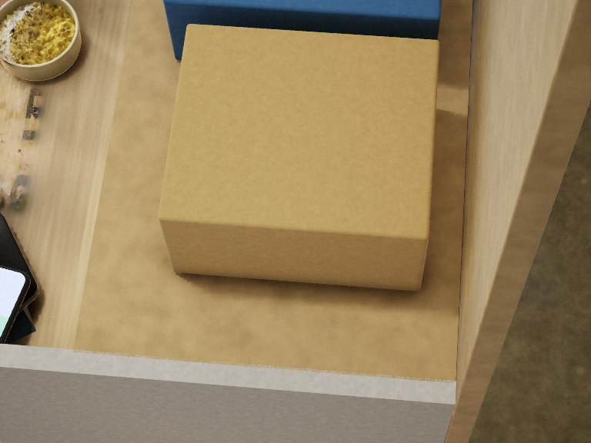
Operator: Depth to the surface at 410,108, please.
a: 625 mm
b: 1165 mm
Robot: a
Operator: Depth to the surface at 567,7, please.
a: 167 mm
b: 332 mm
Robot: b
Operator: Depth to the surface at 347,84, please.
a: 2815 mm
b: 632 mm
c: 299 mm
d: 1334 mm
Robot: b
